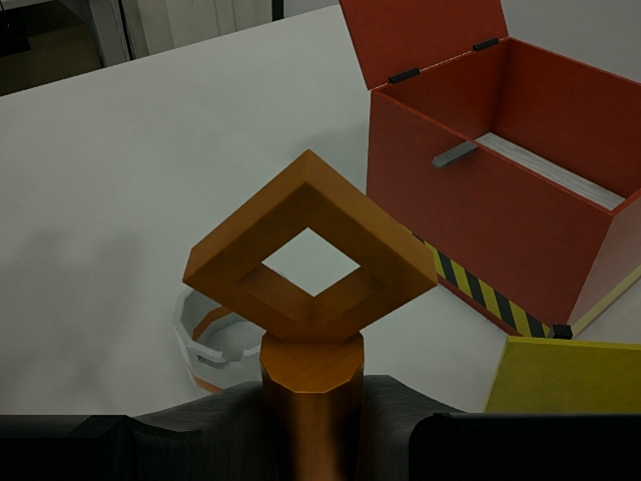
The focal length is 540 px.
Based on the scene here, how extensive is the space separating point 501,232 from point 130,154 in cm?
32.9

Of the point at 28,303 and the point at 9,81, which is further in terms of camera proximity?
the point at 9,81

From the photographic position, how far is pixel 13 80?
4.698 ft

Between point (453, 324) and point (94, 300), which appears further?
point (94, 300)

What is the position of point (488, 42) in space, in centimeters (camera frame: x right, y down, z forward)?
(11.6, -13.7, 36.8)

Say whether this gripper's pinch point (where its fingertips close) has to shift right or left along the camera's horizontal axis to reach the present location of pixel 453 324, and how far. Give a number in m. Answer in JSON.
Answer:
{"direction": "right", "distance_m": 0.081}

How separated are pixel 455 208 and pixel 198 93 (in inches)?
13.78

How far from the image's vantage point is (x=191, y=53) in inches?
25.02

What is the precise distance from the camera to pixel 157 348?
1.036ft

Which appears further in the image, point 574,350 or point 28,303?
point 28,303

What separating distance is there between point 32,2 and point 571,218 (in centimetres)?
131.7

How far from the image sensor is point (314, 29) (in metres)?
0.690

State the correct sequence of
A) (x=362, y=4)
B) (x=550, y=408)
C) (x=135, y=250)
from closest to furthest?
1. (x=550, y=408)
2. (x=362, y=4)
3. (x=135, y=250)

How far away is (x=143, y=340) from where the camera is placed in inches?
12.61

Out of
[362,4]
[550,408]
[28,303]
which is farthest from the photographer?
[28,303]

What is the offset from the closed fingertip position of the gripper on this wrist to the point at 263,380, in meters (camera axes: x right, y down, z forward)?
(-0.007, -0.016, -0.027)

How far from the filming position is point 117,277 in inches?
14.18

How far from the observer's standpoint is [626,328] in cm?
31.9

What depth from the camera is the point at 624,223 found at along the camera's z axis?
9.68 inches

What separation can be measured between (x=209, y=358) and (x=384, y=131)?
0.553 ft

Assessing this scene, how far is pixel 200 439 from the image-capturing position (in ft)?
0.163

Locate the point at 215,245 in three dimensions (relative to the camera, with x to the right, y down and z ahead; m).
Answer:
(-0.012, 0.001, 0.063)

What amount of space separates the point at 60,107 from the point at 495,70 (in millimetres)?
412

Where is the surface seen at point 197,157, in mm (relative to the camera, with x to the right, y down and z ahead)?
(-106, -71, 467)

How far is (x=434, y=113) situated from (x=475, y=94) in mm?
44

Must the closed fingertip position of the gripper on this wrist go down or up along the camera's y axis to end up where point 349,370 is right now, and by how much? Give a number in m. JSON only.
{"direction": "up", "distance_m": 0.018}

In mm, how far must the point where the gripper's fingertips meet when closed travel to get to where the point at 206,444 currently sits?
53
